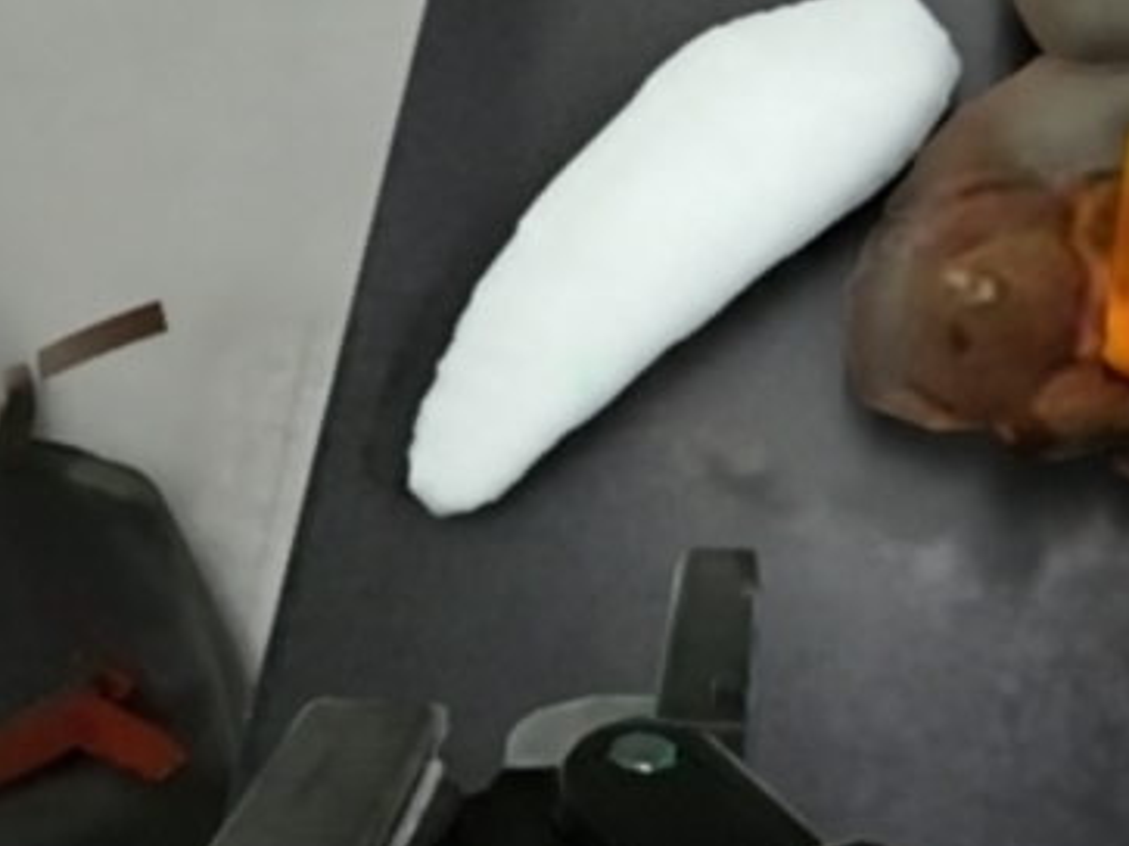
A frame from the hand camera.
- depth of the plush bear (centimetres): 22.8
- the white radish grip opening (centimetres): 3.3
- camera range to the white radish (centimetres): 24.4
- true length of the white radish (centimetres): 9.9
